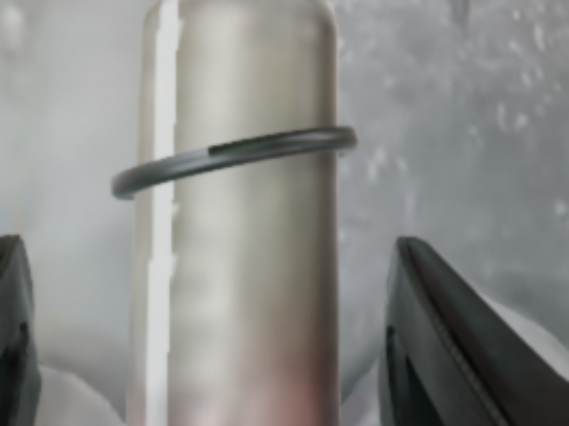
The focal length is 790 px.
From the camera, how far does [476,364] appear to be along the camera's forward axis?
0.083 meters

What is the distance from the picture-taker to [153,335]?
3.56 inches

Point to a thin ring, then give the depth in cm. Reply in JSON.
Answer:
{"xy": [159, 168], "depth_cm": 8.8}

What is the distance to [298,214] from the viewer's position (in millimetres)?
92

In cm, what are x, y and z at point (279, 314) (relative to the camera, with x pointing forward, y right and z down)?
(8.9, -0.1, 1.1)

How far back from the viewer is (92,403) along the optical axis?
0.581 ft

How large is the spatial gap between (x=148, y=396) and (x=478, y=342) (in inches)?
1.44

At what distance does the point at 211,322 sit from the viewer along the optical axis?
8.8 centimetres

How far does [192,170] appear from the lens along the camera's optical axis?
0.087 m

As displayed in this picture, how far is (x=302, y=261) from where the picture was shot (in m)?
0.092

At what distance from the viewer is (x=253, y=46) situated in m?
0.090

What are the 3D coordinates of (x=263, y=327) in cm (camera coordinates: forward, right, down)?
(8.9, -0.3, 1.2)

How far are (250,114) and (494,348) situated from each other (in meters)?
0.036
